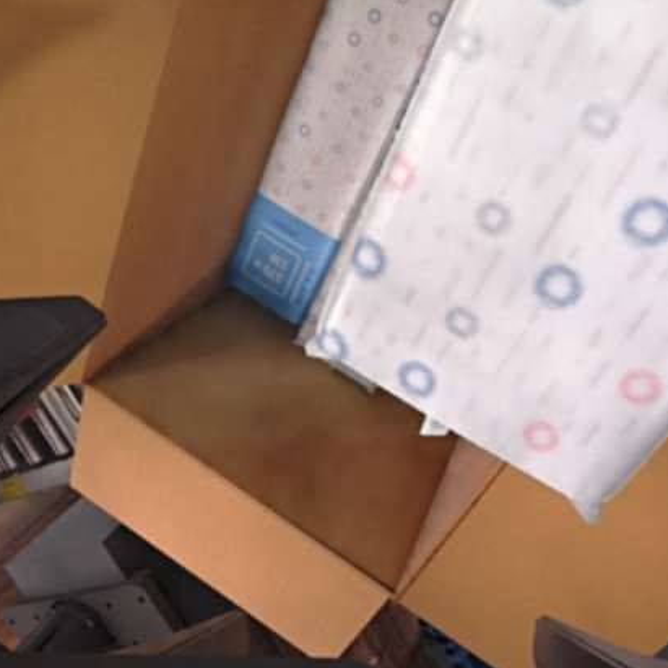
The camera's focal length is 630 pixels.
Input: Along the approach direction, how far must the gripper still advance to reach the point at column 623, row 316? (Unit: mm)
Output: ~10 millimetres
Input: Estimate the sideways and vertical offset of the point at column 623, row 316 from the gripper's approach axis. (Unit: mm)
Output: Right 47 millimetres / up 76 millimetres
